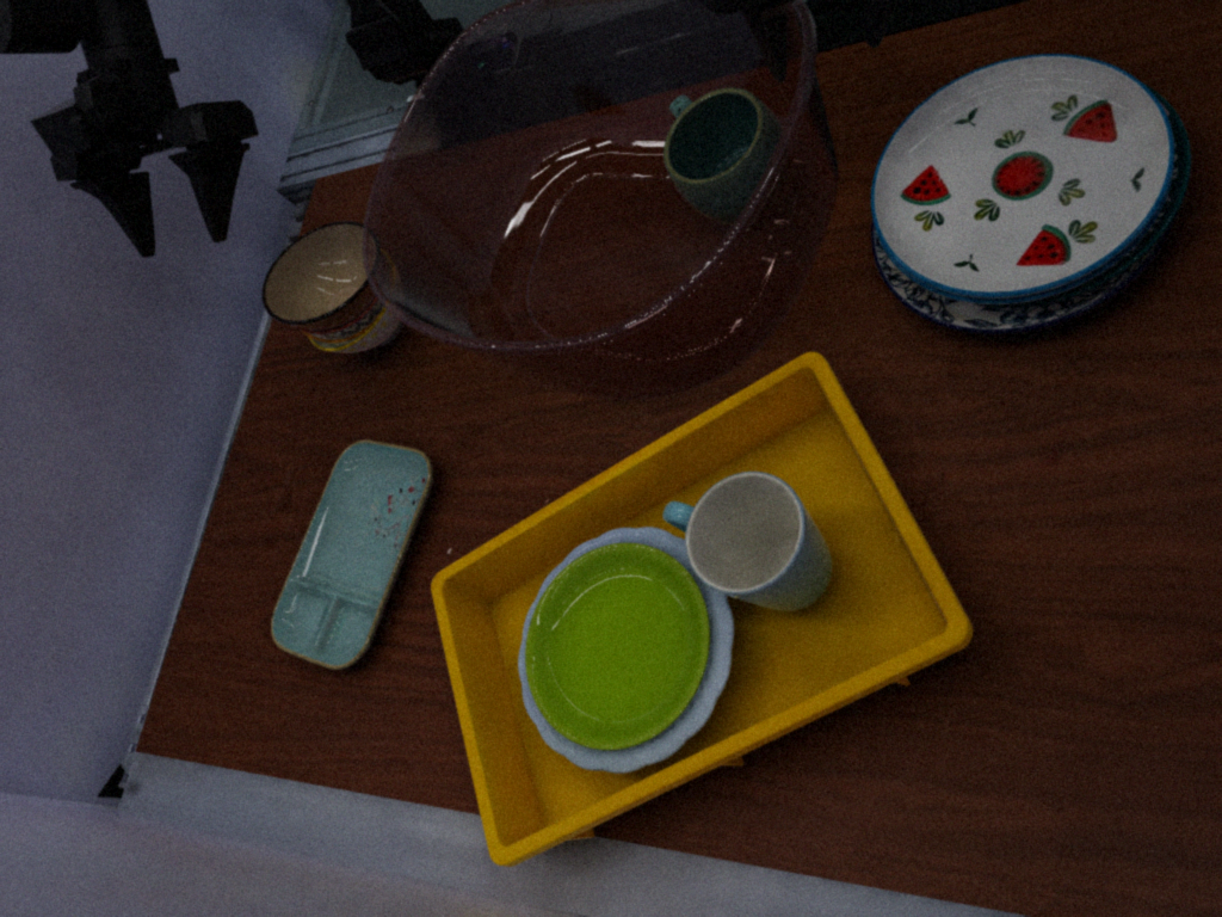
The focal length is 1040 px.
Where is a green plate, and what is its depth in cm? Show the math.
Pixel: (639, 626)
Edge pixels: (617, 543), (617, 749)
Apparent size = 749 − 543 = 206 px
Physical size ≈ 15.5 cm
Distance from the camera = focal length × physical size / apparent size = 1040 × 15.5 / 206 = 78.3 cm
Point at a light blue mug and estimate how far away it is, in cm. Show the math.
Pixel: (760, 557)
Edge pixels: (717, 482), (790, 611)
Apparent size = √((790 − 717)² + (611 − 482)²) = 148 px
Physical size ≈ 10.4 cm
Distance from the camera = focal length × physical size / apparent size = 1040 × 10.4 / 148 = 73.1 cm
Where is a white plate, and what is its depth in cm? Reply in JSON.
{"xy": [997, 165], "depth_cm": 76.8}
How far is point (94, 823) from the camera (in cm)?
83.3
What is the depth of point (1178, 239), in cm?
72.3
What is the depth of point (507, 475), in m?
0.95
